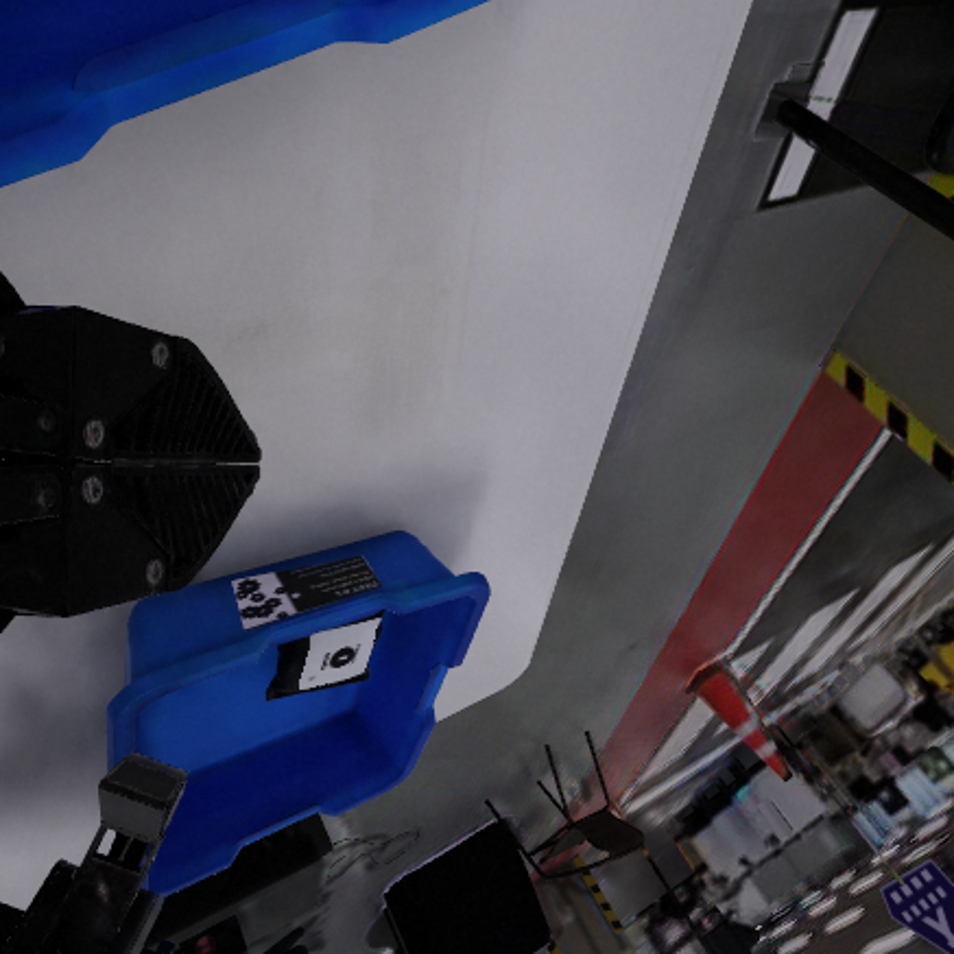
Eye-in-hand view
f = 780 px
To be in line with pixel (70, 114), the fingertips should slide 1.6 inches left.
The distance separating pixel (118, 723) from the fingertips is 11.4 inches.
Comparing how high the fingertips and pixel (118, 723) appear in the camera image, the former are higher.
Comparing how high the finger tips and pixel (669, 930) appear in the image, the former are higher.
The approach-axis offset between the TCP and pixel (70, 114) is 0.3 inches.
